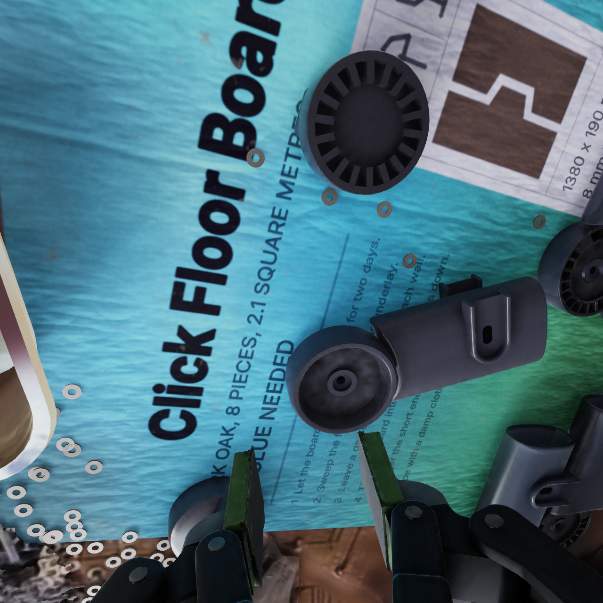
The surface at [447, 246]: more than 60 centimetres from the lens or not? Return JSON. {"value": false}
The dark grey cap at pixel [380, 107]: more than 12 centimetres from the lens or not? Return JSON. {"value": true}
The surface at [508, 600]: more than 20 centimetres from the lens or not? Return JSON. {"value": false}
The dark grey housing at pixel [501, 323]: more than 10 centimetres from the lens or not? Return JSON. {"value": true}
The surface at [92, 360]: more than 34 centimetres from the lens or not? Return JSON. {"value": false}
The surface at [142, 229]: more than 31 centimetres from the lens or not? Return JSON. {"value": false}
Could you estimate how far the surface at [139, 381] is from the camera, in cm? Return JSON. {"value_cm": 23.8}
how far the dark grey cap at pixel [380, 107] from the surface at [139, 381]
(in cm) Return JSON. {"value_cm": 19.2}
